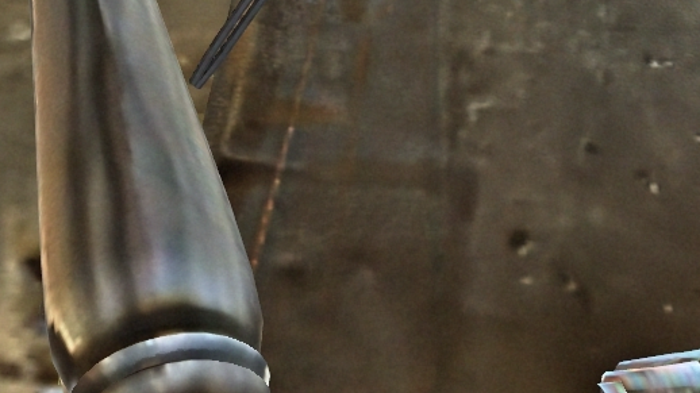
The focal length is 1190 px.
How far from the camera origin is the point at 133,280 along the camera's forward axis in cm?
28.8

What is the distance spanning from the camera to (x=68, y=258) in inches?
11.82

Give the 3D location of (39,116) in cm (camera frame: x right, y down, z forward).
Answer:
(-8.9, -2.3, 34.7)

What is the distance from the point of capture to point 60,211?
31.2 centimetres

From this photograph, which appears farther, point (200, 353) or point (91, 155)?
point (91, 155)

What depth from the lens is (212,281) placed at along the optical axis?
0.294m

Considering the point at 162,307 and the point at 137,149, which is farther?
the point at 137,149

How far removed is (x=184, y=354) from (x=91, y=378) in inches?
0.89

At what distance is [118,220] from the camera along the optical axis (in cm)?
30.0

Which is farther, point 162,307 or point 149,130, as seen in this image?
point 149,130

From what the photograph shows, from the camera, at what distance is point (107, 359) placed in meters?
0.279

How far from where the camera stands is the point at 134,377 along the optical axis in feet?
0.899

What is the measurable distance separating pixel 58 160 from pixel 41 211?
15 mm

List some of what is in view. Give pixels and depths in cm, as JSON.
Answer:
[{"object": "dark slender strip", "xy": [215, 61], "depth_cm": 32.7}, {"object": "turned wooden leg", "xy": [130, 376], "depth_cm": 27.4}]

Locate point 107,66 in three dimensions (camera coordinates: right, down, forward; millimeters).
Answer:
(-69, -37, 343)

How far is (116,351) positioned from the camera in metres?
0.278

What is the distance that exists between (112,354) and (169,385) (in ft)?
0.053
